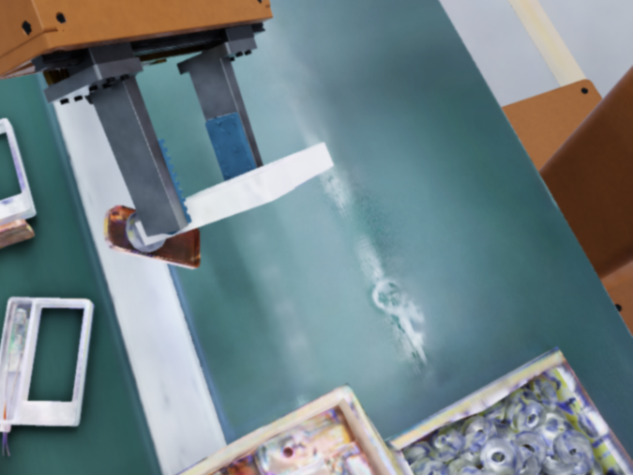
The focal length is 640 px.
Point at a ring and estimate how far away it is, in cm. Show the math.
Pixel: (518, 422)
Edge pixels: (513, 426), (543, 406)
Apparent size = √((543 - 513)² + (426 - 406)²) = 36 px
Actual size ≈ 2.2 cm
Depth = focal length · actual size / apparent size = 640 · 2.2 / 36 = 39.1 cm
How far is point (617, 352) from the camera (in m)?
0.453
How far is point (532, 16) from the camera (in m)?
1.471
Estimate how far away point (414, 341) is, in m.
0.455
